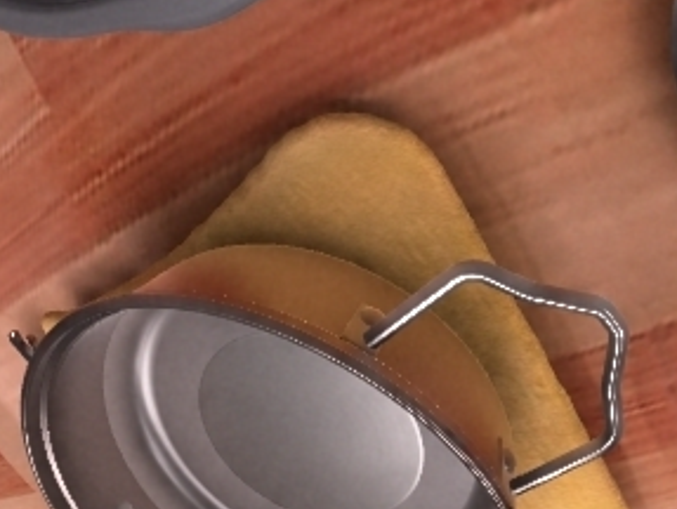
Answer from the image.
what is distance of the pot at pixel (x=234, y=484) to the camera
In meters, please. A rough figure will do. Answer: That's 0.15 m.
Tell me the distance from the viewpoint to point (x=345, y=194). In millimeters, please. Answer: Roughly 112 mm.
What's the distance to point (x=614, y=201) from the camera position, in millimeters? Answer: Around 105 mm.
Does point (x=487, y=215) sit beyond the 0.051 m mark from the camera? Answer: Yes
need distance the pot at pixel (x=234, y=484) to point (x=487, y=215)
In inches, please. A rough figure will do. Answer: Just about 4 in.
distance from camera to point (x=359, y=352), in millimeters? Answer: Around 87 mm.
